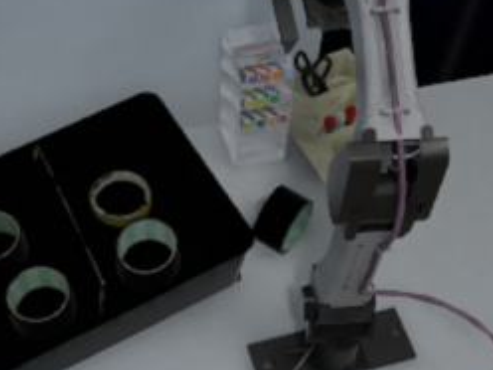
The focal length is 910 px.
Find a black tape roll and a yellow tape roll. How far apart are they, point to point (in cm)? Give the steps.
Black tape roll: at (2, 219), depth ≈ 126.4 cm
Yellow tape roll: at (130, 178), depth ≈ 133.7 cm
Difference in the image plane ≈ 17.9 cm
Depth difference = 133.7 - 126.4 = 7.3 cm
Straight-line distance = √(difference in the image plane² + depth difference²) = √(17.9² + 7.3²) = 19.3 cm
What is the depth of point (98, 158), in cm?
136.4
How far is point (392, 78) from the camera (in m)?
0.815
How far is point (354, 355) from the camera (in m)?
1.167
